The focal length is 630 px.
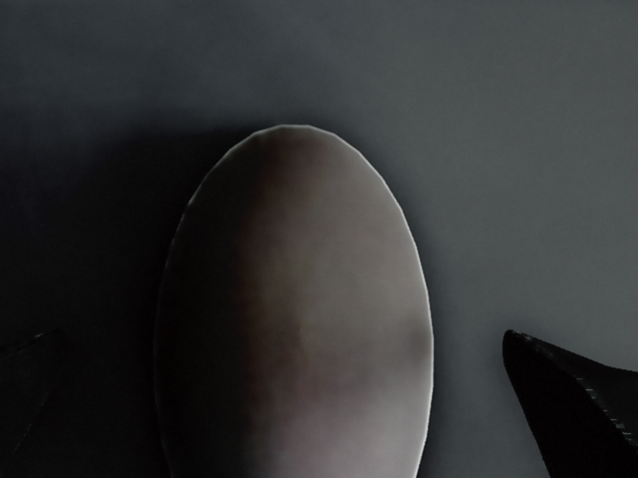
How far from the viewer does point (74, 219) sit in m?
0.152

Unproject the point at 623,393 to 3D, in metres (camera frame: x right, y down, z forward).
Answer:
(0.042, 0.021, 0.087)

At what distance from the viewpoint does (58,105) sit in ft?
0.522

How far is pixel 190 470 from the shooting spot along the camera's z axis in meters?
0.116

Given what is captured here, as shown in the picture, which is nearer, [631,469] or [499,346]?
[631,469]

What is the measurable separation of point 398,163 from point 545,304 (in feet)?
0.159

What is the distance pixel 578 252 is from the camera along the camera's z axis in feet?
0.500

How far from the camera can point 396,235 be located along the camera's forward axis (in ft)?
0.420

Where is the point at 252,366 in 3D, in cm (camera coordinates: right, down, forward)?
(-1.2, 2.3, 11.2)

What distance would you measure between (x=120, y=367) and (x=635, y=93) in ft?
0.473

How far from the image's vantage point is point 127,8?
16.6 centimetres

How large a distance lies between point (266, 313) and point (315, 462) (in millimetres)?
27

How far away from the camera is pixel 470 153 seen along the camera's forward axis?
0.158 m

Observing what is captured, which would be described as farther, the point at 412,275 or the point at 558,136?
the point at 558,136

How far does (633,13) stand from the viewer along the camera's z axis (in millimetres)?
168

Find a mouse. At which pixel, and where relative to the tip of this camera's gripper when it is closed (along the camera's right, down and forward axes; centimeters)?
(274,262), offset (-0.1, -1.5, -1.7)

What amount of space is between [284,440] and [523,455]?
0.061 m

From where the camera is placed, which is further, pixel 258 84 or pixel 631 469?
pixel 258 84
